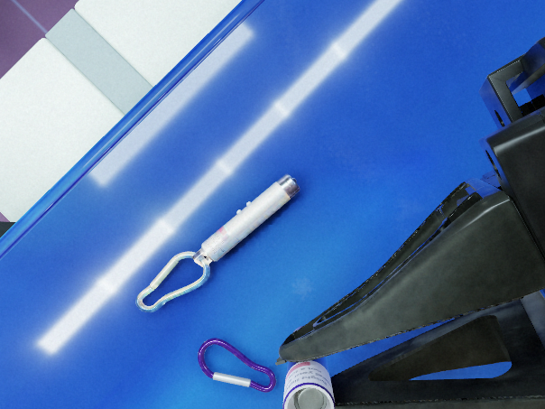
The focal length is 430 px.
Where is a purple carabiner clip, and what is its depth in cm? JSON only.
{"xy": [204, 347], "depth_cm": 23.8}
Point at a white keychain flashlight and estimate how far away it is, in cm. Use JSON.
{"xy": [282, 187], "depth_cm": 23.1}
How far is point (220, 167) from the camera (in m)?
0.244
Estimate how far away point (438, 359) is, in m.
0.129
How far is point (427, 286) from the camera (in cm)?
8.9
